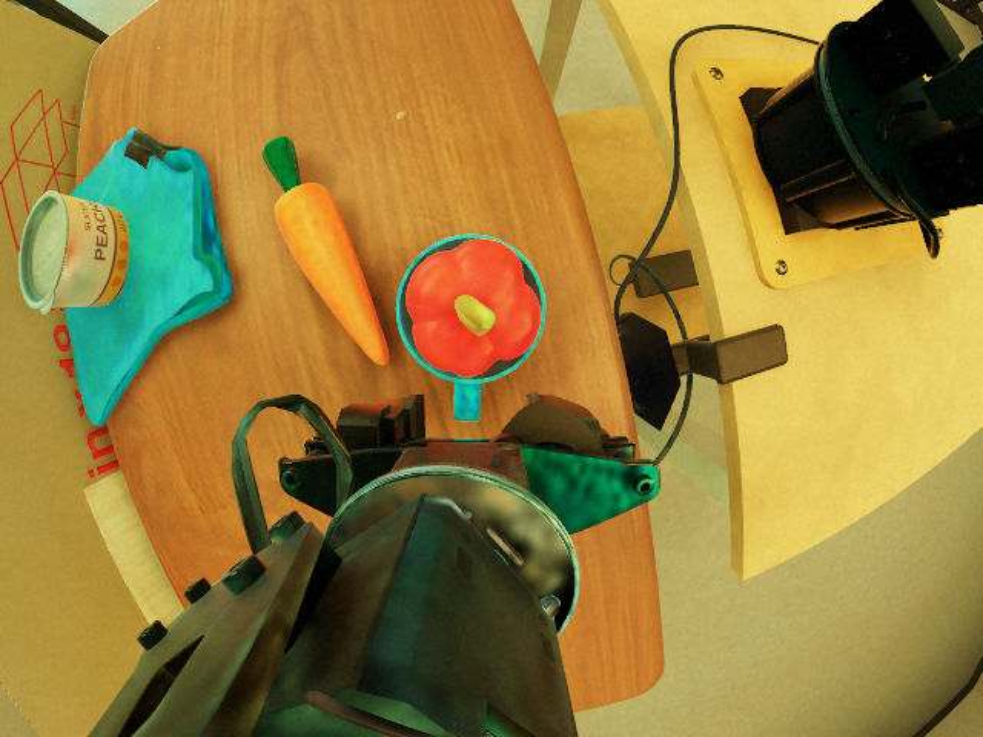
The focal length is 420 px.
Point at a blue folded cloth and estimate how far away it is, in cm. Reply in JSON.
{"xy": [149, 177], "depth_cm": 16.5}
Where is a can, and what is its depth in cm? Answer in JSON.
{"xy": [100, 232], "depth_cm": 15.0}
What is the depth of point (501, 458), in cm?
8.9
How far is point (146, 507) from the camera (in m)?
0.211
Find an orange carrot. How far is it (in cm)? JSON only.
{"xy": [303, 221], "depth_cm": 16.5}
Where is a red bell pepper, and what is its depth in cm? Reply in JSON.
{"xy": [464, 318], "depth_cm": 12.7}
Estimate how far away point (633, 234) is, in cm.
73.4
